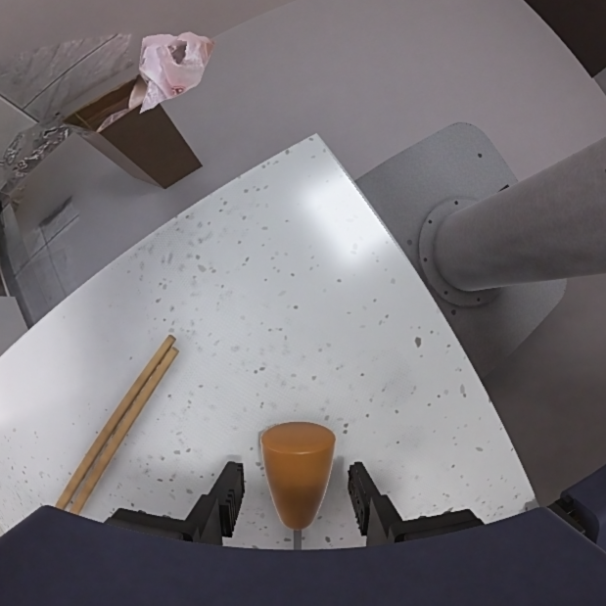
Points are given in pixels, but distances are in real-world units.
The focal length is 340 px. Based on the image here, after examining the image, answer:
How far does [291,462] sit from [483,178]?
813mm

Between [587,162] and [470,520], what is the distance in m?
0.382

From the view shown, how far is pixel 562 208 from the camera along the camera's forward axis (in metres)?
0.299

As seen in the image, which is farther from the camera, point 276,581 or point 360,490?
point 360,490

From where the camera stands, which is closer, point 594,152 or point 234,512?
point 234,512

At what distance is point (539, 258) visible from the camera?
14.83 inches

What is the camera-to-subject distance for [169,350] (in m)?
0.158

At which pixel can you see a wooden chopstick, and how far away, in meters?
(99, 469), 0.156 meters

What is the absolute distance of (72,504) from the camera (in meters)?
0.157

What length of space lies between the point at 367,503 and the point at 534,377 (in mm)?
745

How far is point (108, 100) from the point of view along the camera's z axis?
57.0 cm

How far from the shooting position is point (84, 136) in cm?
64.8

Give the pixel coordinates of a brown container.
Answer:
(152, 155)

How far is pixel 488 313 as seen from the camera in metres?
0.706

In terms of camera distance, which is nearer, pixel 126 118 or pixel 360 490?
pixel 360 490

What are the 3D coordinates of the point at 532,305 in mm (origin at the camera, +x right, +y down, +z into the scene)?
(575, 16, 709)

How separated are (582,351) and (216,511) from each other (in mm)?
803

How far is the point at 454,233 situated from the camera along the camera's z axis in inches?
23.30

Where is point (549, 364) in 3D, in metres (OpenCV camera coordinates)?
(0.574, 0.153, 0.629)
